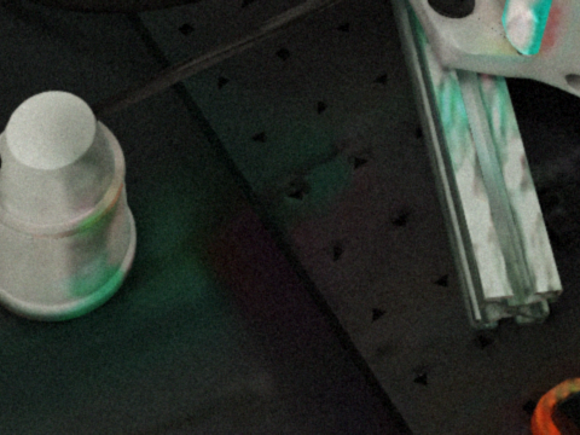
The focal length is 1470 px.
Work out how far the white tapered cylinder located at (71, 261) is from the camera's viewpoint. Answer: roughly 453mm
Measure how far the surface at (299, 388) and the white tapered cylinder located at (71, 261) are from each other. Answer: roughly 85mm
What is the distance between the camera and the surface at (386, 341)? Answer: roughly 475mm
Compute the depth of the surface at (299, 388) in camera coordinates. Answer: roughly 477mm
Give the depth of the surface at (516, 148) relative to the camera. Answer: roughly 485mm
